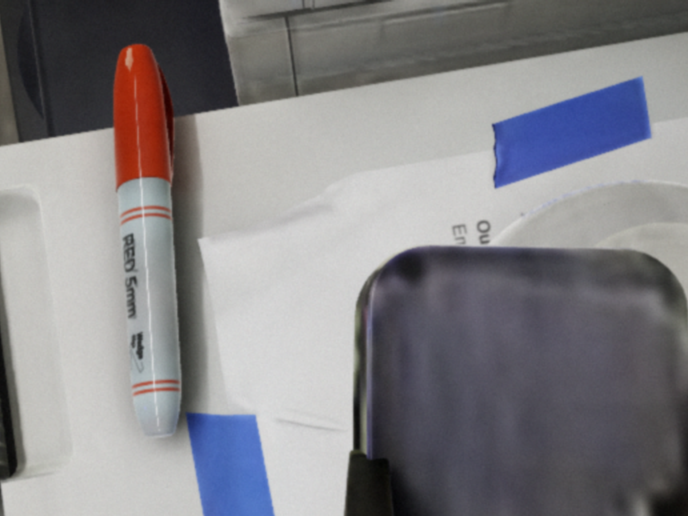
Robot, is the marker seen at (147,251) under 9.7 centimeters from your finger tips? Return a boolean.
false
